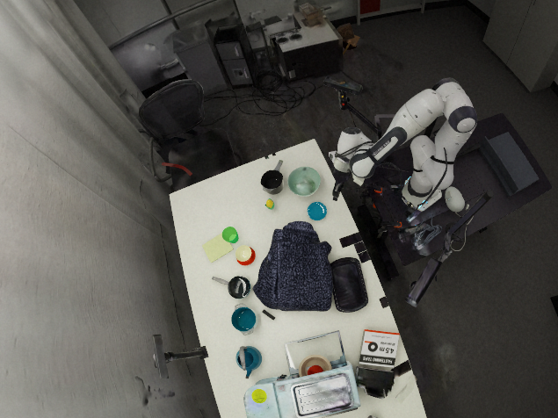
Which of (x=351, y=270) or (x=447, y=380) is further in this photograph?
(x=447, y=380)

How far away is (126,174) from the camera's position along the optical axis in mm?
1817

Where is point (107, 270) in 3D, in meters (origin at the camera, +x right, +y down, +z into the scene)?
(-0.778, 0.285, 1.223)

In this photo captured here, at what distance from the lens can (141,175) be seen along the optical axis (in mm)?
1978

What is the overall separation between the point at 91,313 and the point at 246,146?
2032 mm

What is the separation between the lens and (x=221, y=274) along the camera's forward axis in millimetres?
1489

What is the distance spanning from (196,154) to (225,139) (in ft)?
0.81

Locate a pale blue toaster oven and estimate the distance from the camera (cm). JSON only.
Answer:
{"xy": [330, 388], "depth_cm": 103.1}

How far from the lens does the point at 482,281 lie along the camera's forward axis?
193.2 cm

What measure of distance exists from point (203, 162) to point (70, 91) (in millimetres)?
1066

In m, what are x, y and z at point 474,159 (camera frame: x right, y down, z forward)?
(1.171, -0.294, 1.562)

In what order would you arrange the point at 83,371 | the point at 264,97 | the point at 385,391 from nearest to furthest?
the point at 83,371 < the point at 385,391 < the point at 264,97

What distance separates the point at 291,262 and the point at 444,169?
0.74 metres

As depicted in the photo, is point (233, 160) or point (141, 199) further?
point (233, 160)

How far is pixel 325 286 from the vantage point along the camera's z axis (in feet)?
4.18

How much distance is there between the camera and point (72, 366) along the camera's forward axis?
77.7 centimetres

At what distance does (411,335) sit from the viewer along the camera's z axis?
1.89 meters

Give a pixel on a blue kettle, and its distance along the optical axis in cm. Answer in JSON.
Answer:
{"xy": [248, 363], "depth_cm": 129.4}

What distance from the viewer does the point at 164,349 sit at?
1.45 m

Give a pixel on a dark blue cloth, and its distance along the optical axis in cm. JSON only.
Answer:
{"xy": [306, 275], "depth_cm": 128.1}

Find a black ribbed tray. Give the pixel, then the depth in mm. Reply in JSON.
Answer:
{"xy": [350, 294], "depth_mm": 1353}
